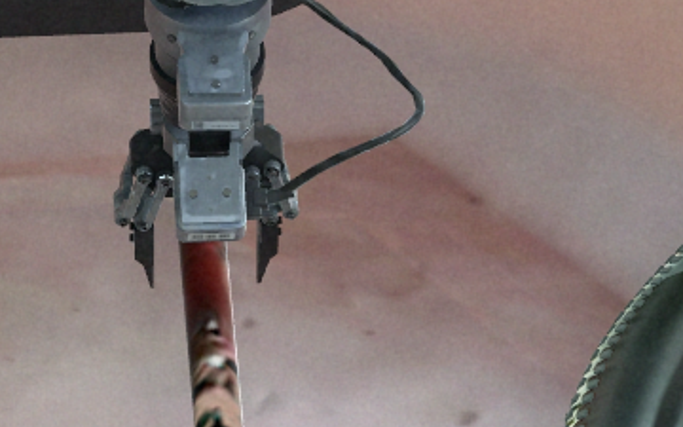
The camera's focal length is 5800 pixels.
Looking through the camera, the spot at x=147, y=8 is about 340 cm away.
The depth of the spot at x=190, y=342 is 358 cm.
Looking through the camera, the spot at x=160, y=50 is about 342 cm away.
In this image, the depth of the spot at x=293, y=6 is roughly 375 cm.
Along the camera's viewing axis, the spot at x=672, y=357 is 354 cm out.
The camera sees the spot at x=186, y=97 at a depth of 335 cm.
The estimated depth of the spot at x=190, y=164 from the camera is 345 cm.
